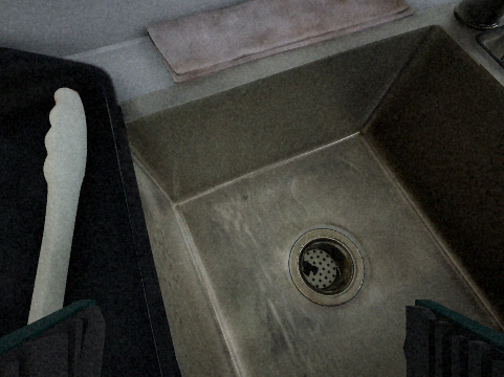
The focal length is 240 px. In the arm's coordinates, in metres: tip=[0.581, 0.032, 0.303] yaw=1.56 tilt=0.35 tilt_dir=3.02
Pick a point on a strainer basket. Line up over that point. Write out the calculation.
Strainer basket: pixel (327, 280)
Going straight down, the gripper lands at: (244, 304)
Error right in the picture ≈ 0.135 m
Error up in the picture ≈ 0.035 m
Picture right, in the arm's axes = (cos(yaw), sin(yaw)) = (cos(1.56), sin(1.56)) = (0.011, 1.000)
Picture up, in the arm's axes = (-sin(yaw), cos(yaw)) = (-1.000, 0.011)
Move = error right × picture right + error up × picture up = 0.135 × (0.011, 1.000) + 0.035 × (-1.000, 0.011) = (-0.034, 0.135) m
Target = tip + move = (0.581, 0.032) + (-0.034, 0.135) = (0.547, 0.167) m
Length of the move = √((-0.034)² + 0.135²) = 0.139 m
Lined up already (within 0.02 m)? 0.139 ≥ 0.02, so no
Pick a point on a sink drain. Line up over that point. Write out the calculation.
Sink drain: pixel (352, 289)
Going straight down, the gripper lands at: (244, 304)
Error right in the picture ≈ 0.154 m
Error up in the picture ≈ 0.021 m
Picture right, in the arm's axes = (cos(yaw), sin(yaw)) = (cos(1.56), sin(1.56)) = (0.011, 1.000)
Picture up, in the arm's axes = (-sin(yaw), cos(yaw)) = (-1.000, 0.011)
Move = error right × picture right + error up × picture up = 0.154 × (0.011, 1.000) + 0.021 × (-1.000, 0.011) = (-0.019, 0.154) m
Target = tip + move = (0.581, 0.032) + (-0.019, 0.154) = (0.562, 0.186) m
Length of the move = √((-0.019)² + 0.154²) = 0.155 m
Lined up already (within 0.02 m)? 0.155 ≥ 0.02, so no
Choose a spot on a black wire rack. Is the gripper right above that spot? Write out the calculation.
Black wire rack: pixel (494, 29)
Going straight down, the gripper lands at: (244, 304)
Error right in the picture ≈ 0.266 m
Error up in the picture ≈ 0.286 m
Picture right, in the arm's axes = (cos(yaw), sin(yaw)) = (cos(1.56), sin(1.56)) = (0.011, 1.000)
Picture up, in the arm's axes = (-sin(yaw), cos(yaw)) = (-1.000, 0.011)
Move = error right × picture right + error up × picture up = 0.266 × (0.011, 1.000) + 0.286 × (-1.000, 0.011) = (-0.283, 0.269) m
Target = tip + move = (0.581, 0.032) + (-0.283, 0.269) = (0.298, 0.301) m
Length of the move = √((-0.283)² + 0.269²) = 0.390 m
Lined up (within 0.02 m)? 0.390 ≥ 0.02, so no
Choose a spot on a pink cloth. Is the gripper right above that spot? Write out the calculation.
Pink cloth: pixel (300, 8)
Going straight down, the gripper lands at: (244, 304)
Error right in the picture ≈ 0.053 m
Error up in the picture ≈ 0.298 m
Picture right, in the arm's axes = (cos(yaw), sin(yaw)) = (cos(1.56), sin(1.56)) = (0.011, 1.000)
Picture up, in the arm's axes = (-sin(yaw), cos(yaw)) = (-1.000, 0.011)
Move = error right × picture right + error up × picture up = 0.053 × (0.011, 1.000) + 0.298 × (-1.000, 0.011) = (-0.297, 0.056) m
Target = tip + move = (0.581, 0.032) + (-0.297, 0.056) = (0.284, 0.088) m
Length of the move = √((-0.297)² + 0.056²) = 0.302 m
Lined up (within 0.02 m)? 0.302 ≥ 0.02, so no
